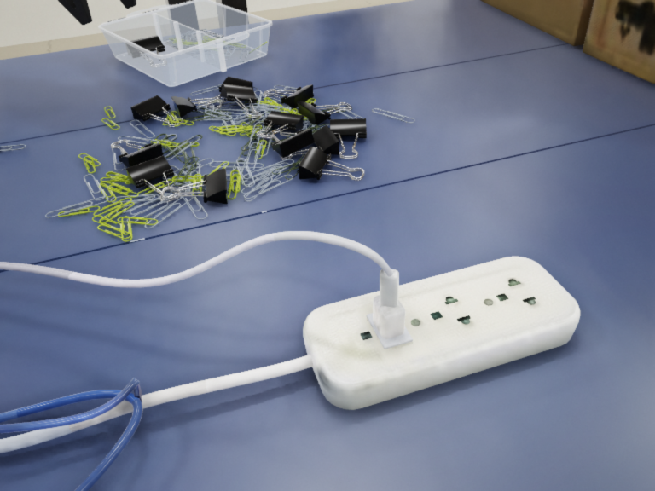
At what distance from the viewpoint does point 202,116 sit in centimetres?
54.8

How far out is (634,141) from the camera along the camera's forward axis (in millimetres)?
482

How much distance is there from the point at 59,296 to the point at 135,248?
59 mm

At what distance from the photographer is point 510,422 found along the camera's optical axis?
0.28m

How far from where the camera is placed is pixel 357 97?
57.4 centimetres

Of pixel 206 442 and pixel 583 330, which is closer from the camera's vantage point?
pixel 206 442

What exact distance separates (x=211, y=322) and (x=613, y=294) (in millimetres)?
240

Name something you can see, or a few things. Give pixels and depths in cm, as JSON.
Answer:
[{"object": "blue cable", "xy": [122, 443], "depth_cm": 24.6}, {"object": "black binder clip", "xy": [306, 95], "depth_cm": 56.6}, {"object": "white power strip", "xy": [478, 304], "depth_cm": 30.9}, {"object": "clear plastic divided box", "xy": [181, 32], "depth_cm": 67.2}]

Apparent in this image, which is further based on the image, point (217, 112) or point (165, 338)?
point (217, 112)

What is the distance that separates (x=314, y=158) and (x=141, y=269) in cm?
16.5

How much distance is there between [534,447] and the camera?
0.26 m

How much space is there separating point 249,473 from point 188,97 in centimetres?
40.9

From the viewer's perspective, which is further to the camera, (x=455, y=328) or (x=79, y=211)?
(x=79, y=211)

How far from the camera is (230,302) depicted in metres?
0.35

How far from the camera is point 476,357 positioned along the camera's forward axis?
287mm

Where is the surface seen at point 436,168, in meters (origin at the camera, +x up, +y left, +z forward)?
(0.063, -0.088, 0.461)

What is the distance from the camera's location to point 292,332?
1.069 ft

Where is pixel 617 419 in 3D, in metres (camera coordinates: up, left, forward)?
(-0.084, -0.139, 0.273)
